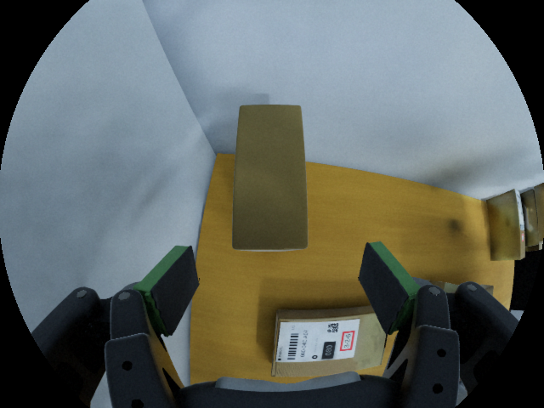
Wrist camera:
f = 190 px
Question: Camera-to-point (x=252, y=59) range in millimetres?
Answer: 155 millimeters

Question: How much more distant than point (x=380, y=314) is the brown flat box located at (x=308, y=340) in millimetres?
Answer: 174 millimeters

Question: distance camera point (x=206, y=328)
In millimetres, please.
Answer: 278 millimeters

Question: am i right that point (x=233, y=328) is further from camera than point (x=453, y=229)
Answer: no

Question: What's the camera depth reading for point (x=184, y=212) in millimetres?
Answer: 271 millimeters

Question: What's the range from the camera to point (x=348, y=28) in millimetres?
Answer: 104 millimeters

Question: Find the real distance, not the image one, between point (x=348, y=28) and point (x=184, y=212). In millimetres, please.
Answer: 312 millimeters

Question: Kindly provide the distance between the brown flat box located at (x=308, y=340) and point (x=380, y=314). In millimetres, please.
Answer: 239 millimeters

